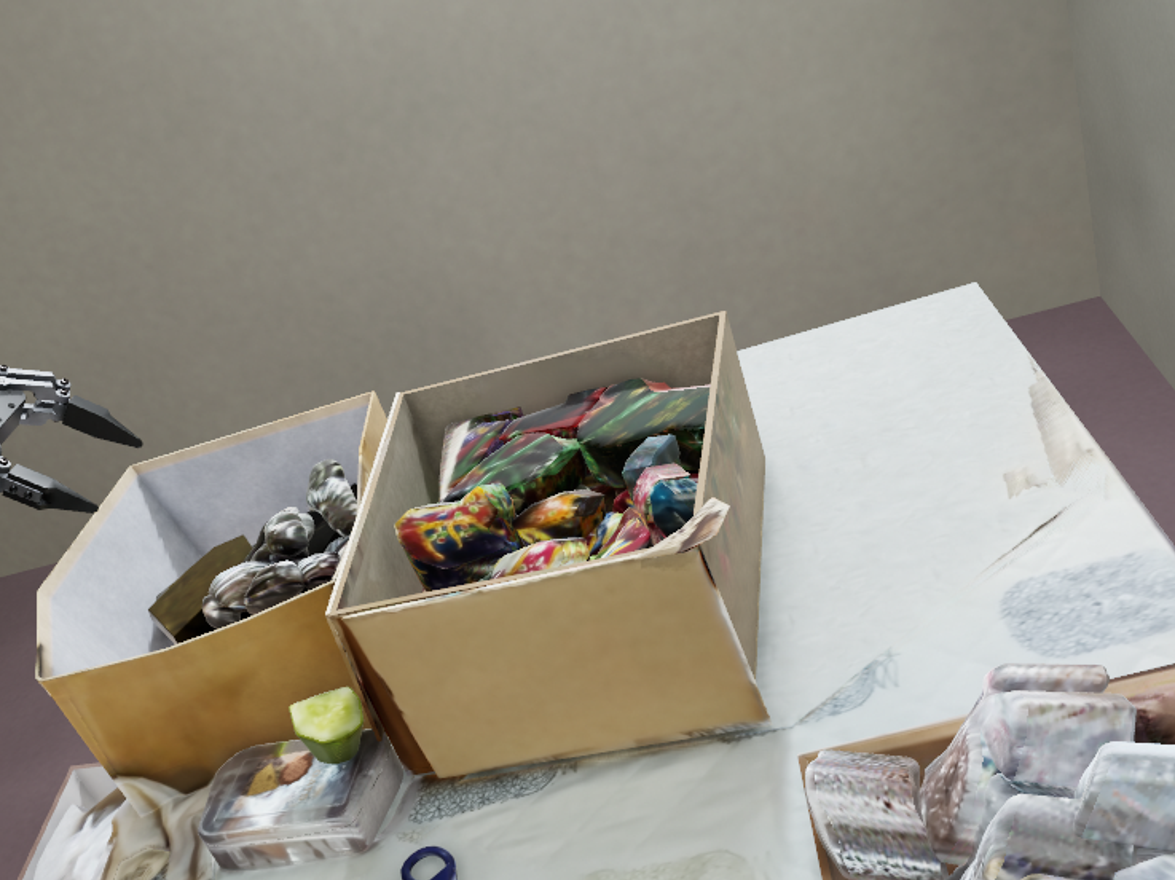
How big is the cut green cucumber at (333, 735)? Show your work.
Actual span ≈ 4.9 cm
Edges: (320, 694), (342, 761)
Apparent span = √((342 - 320)² + (761 - 694)²) = 71 px
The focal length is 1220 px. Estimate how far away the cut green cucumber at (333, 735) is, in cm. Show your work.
Depth = focal length × actual span / apparent span = 1220 × 4.9 / 71 = 84.2 cm
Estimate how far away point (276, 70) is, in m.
2.53
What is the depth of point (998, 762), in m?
0.57
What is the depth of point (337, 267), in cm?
274.2
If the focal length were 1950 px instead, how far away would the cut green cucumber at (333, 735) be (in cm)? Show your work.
Depth = focal length × actual span / apparent span = 1950 × 4.9 / 71 = 134.6 cm
